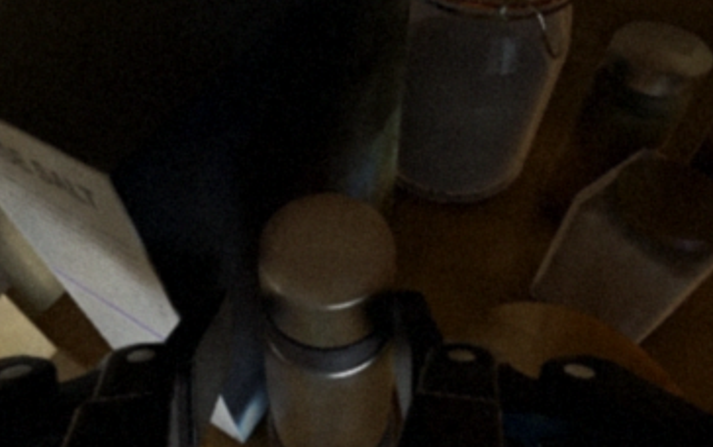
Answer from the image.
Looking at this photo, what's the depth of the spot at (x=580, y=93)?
33.9 cm.
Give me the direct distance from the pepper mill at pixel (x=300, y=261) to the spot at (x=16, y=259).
18.1 cm.
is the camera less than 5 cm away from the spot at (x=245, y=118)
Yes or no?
No.
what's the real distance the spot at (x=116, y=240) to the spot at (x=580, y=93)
30.8 cm.
